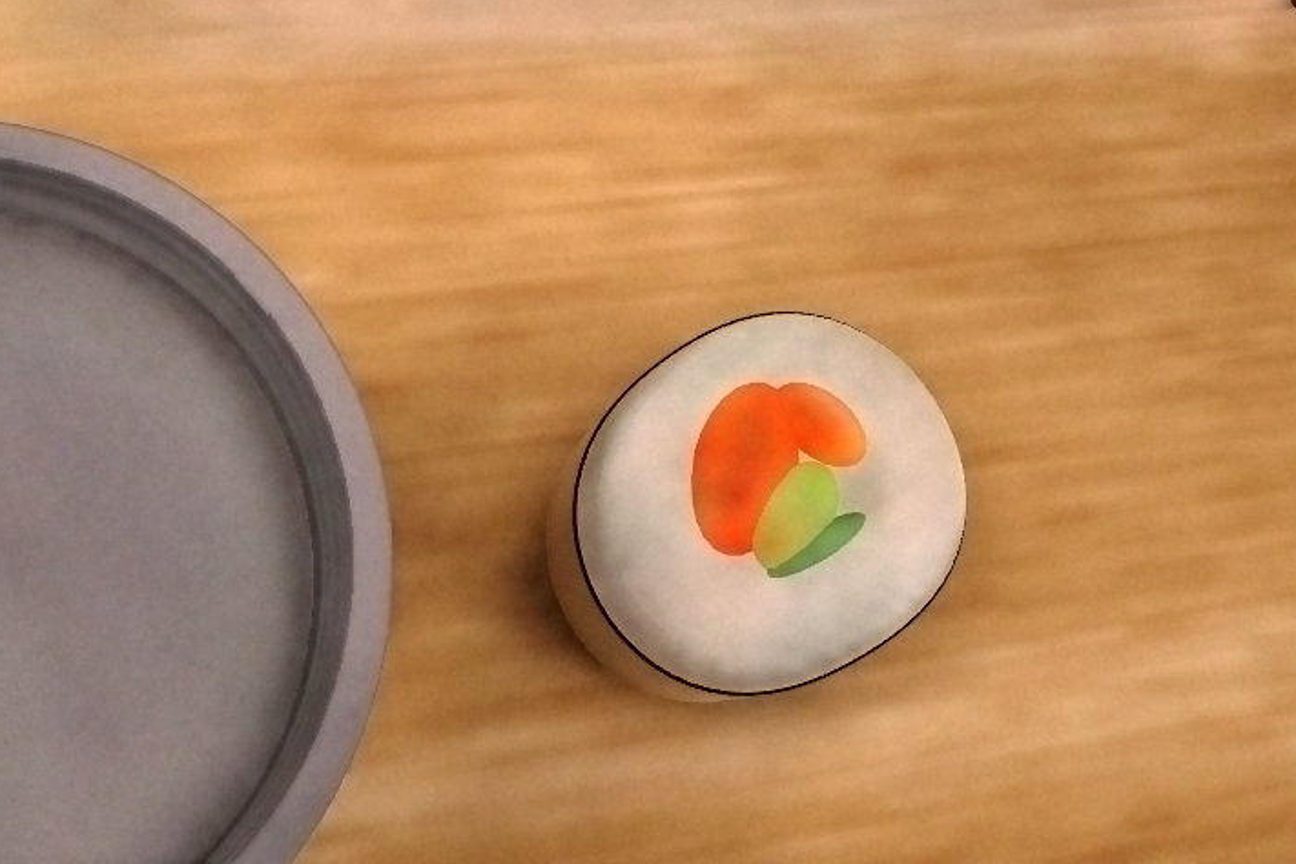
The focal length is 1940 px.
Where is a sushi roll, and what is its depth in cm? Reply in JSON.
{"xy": [821, 502], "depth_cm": 17.6}
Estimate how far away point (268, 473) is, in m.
0.153
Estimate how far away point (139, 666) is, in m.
0.145
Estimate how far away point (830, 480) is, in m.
0.177
